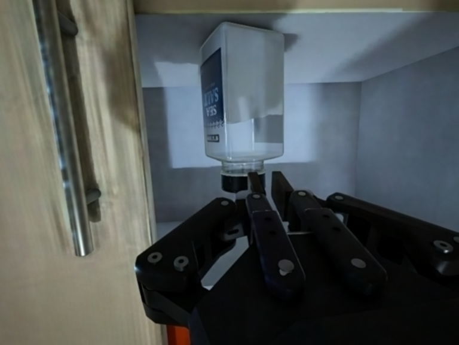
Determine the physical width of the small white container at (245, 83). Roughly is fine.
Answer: 0.09 m.
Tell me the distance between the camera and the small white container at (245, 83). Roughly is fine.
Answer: 0.21 m.
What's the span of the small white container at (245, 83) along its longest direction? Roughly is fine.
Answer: 0.15 m.
